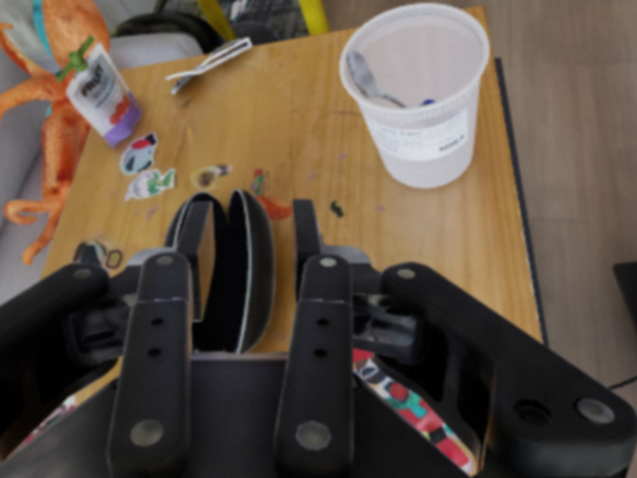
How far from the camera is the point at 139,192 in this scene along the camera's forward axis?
0.623m

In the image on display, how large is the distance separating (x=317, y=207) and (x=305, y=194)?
0.85 inches

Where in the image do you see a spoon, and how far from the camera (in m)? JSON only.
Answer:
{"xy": [366, 87], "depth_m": 0.474}

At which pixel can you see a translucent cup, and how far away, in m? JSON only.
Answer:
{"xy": [415, 34], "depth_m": 0.479}

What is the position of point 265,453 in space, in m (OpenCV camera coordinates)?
(-0.009, 0.033, 0.091)

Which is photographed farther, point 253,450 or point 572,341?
point 572,341

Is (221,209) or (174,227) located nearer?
(174,227)

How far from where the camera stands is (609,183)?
148.5cm

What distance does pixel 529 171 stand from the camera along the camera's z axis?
155.4cm

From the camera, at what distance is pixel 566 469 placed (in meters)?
0.096

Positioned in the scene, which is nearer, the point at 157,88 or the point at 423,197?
the point at 423,197

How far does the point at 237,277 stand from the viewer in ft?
1.748

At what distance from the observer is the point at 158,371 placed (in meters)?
0.095

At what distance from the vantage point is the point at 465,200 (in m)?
0.519

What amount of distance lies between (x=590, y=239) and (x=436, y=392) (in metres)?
1.453

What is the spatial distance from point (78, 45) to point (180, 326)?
50.08 inches

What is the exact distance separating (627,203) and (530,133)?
0.311 meters

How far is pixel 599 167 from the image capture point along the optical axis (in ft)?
4.960

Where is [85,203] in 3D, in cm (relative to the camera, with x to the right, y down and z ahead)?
(-28.0, -4.3, 63.7)

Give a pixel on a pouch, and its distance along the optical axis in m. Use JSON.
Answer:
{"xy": [91, 91], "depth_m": 0.602}
